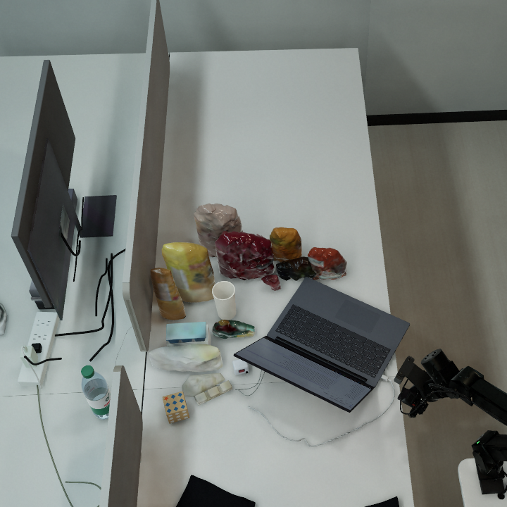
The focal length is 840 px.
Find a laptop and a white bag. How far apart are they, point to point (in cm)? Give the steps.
Laptop: pixel (314, 358), depth: about 236.6 cm
White bag: pixel (193, 358), depth: about 230.1 cm
Difference across the image: about 33.1 cm
Depth difference = 236.6 - 230.1 = 6.5 cm
Straight-line distance = sqrt(difference across the image^2 + depth difference^2) = sqrt(33.1^2 + 6.5^2) = 33.7 cm
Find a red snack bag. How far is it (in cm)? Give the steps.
Location: (241, 252)
Opposite edges: (216, 256), (273, 253)
Span in the image = sqrt((273 - 216)^2 + (256 - 253)^2) = 57 px
True span: about 16.6 cm
Distance = focal length * true span / span in the image = 840 * 16.6 / 57 = 244.6 cm
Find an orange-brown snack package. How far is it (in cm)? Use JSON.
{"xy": [163, 294], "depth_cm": 233.1}
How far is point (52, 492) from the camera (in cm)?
213.1
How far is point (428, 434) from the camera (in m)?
3.059
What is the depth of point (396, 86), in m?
3.804
